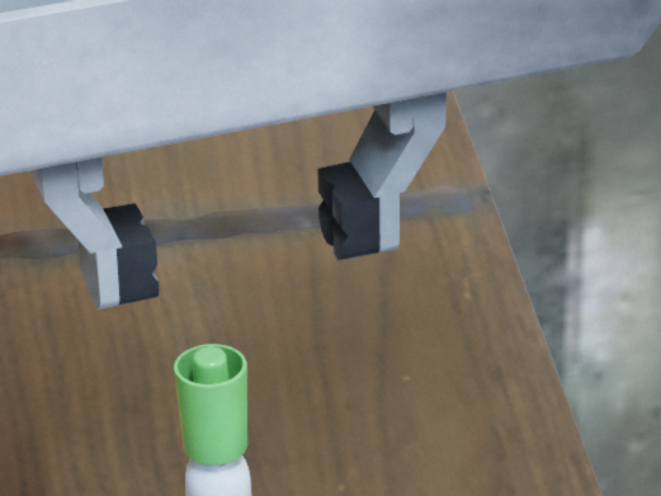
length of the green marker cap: 0.030 metres
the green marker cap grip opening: 0.016 metres
